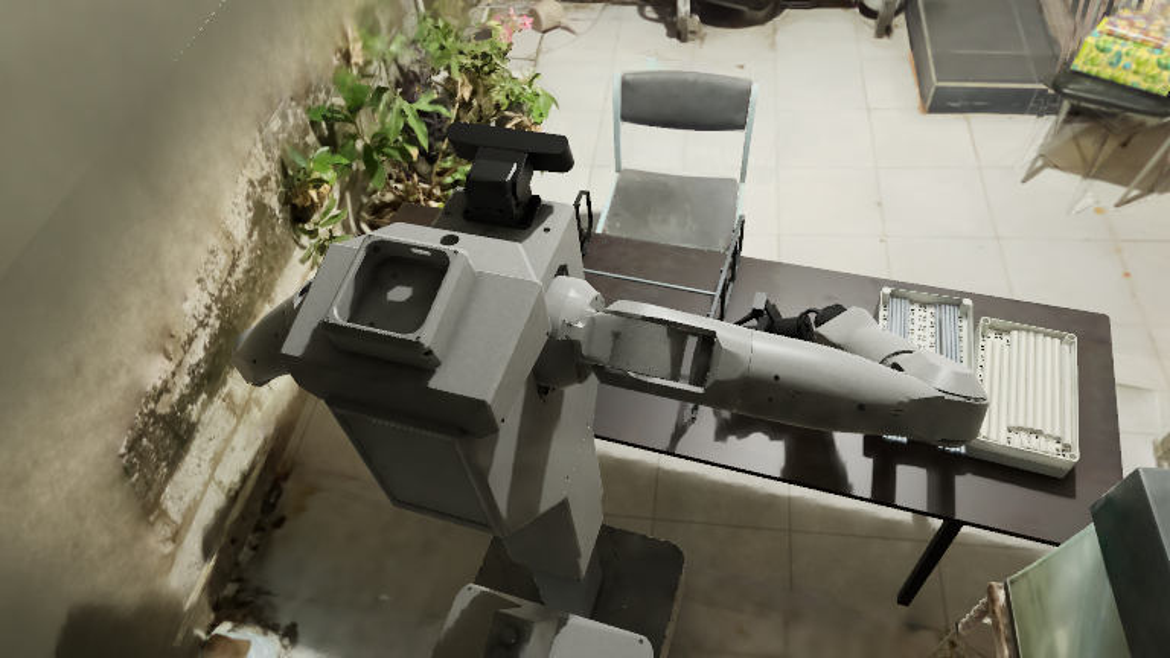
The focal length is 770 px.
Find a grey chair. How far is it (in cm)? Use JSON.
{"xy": [698, 96], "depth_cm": 247.6}
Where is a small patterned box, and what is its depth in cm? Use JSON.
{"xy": [1106, 32], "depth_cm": 257.8}
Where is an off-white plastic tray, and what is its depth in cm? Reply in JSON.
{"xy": [1041, 457], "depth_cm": 145.8}
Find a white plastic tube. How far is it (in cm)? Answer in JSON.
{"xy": [1032, 335], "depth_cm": 163.1}
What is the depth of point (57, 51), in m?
1.60
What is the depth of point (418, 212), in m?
2.14
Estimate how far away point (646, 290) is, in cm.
188.2
